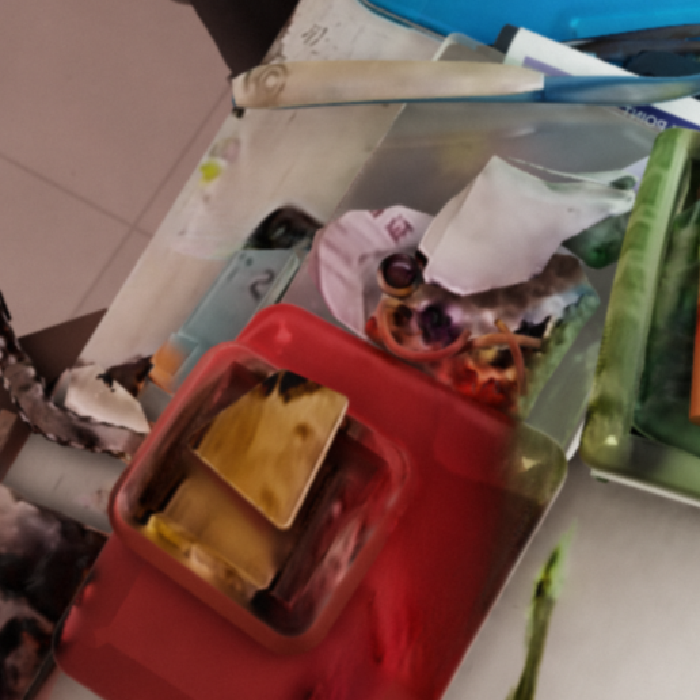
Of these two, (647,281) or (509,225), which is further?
(509,225)

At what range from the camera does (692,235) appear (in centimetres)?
23.8

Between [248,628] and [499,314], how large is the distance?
4.49 inches

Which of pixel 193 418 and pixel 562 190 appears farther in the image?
pixel 562 190

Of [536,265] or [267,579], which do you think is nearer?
[267,579]

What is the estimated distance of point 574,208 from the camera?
26.1 cm

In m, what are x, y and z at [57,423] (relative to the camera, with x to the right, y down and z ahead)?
(-0.092, 0.023, 0.282)

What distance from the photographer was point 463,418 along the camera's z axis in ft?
0.823

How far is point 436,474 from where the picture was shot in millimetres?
246

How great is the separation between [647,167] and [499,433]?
0.085m

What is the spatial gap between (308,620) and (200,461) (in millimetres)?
50

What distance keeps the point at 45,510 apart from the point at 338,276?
0.116m

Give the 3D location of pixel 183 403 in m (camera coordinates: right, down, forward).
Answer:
(-0.044, 0.014, 0.237)

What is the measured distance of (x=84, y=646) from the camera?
23.7 cm

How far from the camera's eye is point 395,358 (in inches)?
10.22

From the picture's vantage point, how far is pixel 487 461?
247 millimetres

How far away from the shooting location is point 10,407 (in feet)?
0.973
